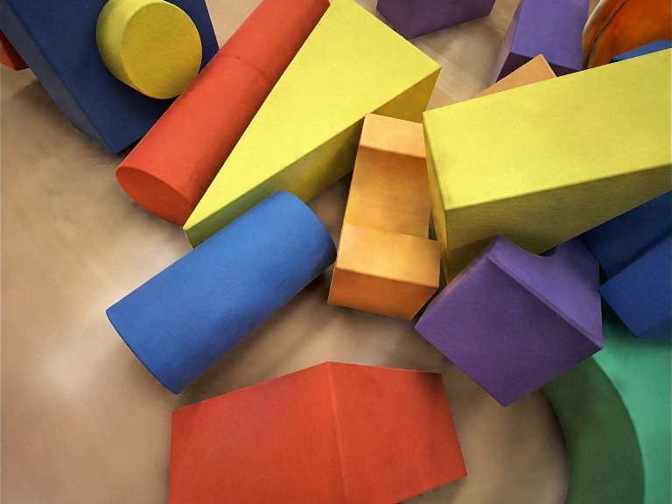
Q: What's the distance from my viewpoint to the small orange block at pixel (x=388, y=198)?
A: Around 6.9 in
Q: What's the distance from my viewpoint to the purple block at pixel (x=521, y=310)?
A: Around 4.3 in
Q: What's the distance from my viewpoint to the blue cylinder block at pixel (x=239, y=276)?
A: Around 5.3 in
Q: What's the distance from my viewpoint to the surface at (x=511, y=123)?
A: Around 4.6 in
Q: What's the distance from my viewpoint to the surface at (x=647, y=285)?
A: Around 4.5 in
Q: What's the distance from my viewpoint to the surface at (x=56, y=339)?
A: Around 6.1 in
